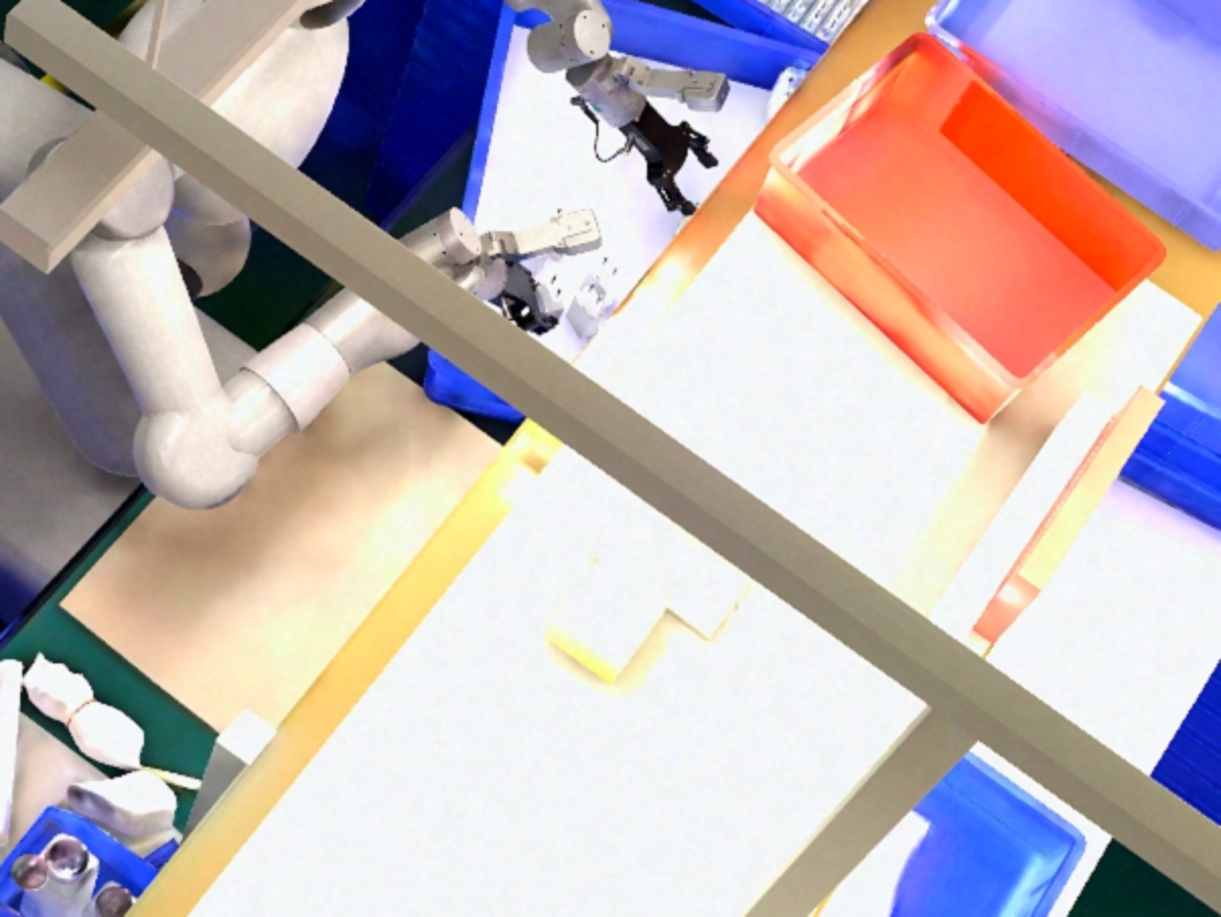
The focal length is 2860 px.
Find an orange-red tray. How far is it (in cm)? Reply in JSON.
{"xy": [873, 218], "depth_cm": 305.0}
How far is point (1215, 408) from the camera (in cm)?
332.2
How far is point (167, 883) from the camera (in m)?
2.548
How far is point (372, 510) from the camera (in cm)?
327.4
